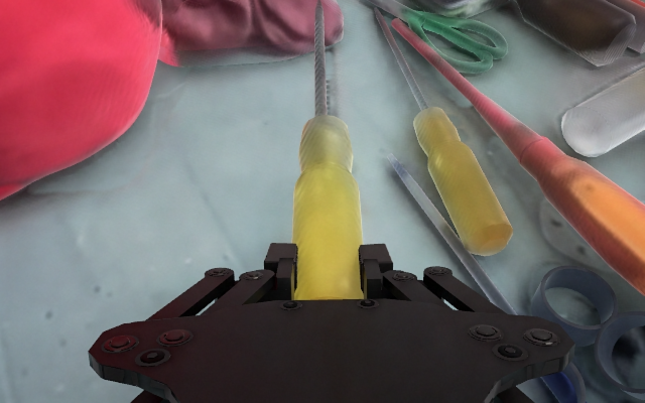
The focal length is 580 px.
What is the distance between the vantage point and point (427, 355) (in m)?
0.103

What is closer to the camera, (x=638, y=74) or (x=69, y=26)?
(x=69, y=26)

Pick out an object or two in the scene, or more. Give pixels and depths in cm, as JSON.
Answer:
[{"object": "translucent little bottle", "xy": [603, 124], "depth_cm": 28.0}, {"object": "orange screwdriver", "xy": [574, 193], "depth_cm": 24.5}, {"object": "yellow screwdriver", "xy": [332, 197], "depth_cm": 17.9}, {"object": "dark grey ring", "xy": [570, 275], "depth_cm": 24.1}, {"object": "green scissors", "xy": [418, 18], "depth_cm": 37.2}]

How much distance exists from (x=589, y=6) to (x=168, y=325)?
32.3 cm

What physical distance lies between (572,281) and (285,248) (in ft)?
0.461

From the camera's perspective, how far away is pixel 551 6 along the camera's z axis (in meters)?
0.352

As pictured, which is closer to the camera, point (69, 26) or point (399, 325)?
point (399, 325)

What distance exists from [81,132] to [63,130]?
0.46 inches

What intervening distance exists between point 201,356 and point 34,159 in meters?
0.204

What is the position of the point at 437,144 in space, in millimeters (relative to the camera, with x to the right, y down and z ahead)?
(56, -28, 282)

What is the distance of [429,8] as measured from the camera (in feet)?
1.260

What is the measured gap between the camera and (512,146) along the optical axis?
27.9 cm

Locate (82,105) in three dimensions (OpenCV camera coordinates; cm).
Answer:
(-10.7, -4.3, 25.8)

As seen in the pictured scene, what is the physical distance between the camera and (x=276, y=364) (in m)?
0.101

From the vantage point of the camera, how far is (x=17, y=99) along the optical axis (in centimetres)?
23.3

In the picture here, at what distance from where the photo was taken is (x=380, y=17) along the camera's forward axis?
0.379 m

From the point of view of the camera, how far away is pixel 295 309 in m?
0.122

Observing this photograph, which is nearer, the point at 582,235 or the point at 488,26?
the point at 582,235
